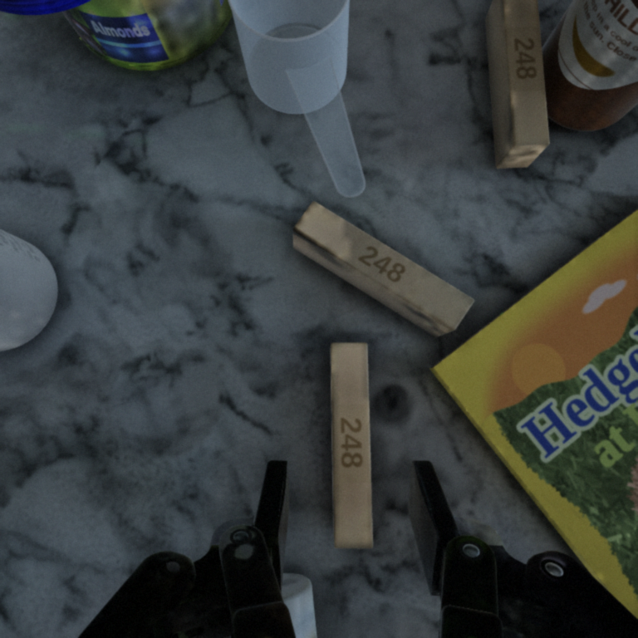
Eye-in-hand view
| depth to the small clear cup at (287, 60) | 19 centimetres |
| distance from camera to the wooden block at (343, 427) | 18 centimetres |
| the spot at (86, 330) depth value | 21 centimetres |
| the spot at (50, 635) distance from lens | 20 centimetres |
